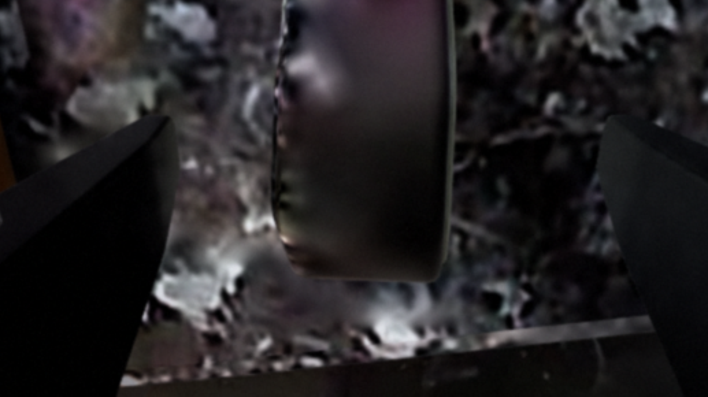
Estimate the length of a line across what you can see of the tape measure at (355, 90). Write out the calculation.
True span ~ 3.0 cm
Endpoints: (274, 87), (455, 95)
Apparent span = sqrt((455 - 274)**2 + (95 - 87)**2) = 181 px
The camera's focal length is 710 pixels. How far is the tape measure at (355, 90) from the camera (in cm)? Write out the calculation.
Distance from the camera = focal length * true span / apparent span = 710 * 3.0 / 181 = 11.8 cm
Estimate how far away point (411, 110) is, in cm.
11.6
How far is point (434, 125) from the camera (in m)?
0.117
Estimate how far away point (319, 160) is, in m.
0.119
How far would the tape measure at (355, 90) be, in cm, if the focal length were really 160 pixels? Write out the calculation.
Distance from the camera = focal length * true span / apparent span = 160 * 3.0 / 181 = 2.7 cm
